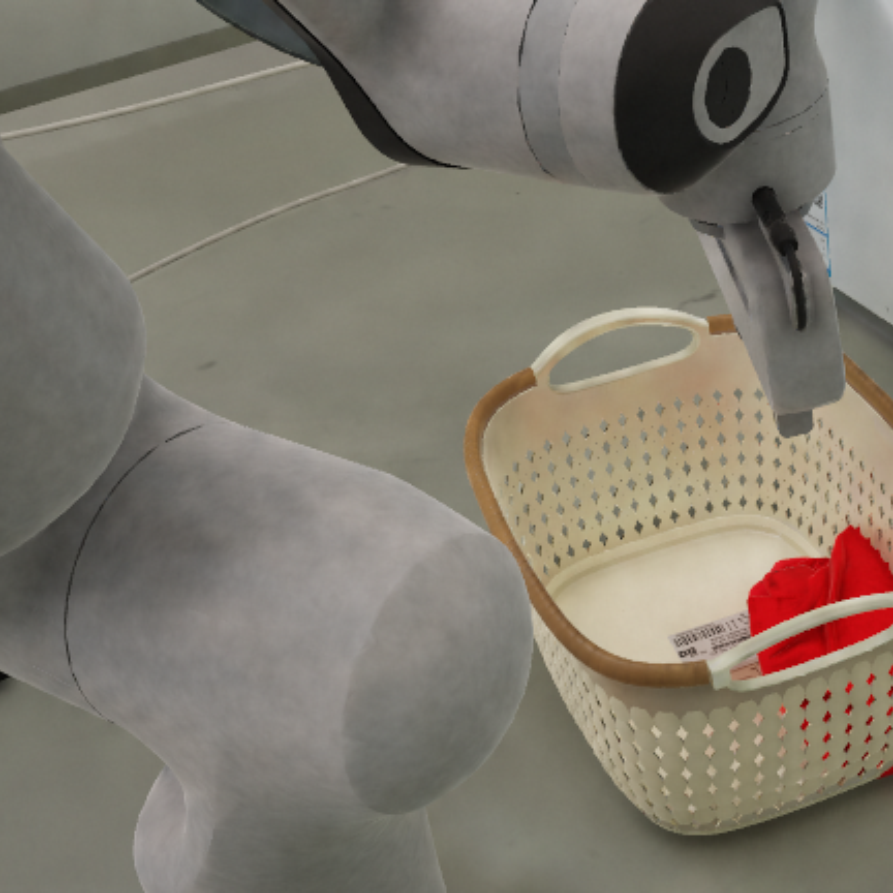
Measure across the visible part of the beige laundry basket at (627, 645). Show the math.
Real size ≈ 31.7 cm
Edges: (641, 308), (846, 791)
Size in the image = √((846 − 641)² + (791 − 308)²) = 525 px
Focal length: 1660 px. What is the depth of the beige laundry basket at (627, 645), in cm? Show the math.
Depth = focal length × real size / size in the image = 1660 × 31.7 / 525 = 100.2 cm
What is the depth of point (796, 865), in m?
0.876
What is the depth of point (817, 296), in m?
0.735
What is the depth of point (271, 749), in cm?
50.0
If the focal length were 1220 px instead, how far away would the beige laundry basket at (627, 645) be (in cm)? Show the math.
Depth = focal length × real size / size in the image = 1220 × 31.7 / 525 = 73.7 cm
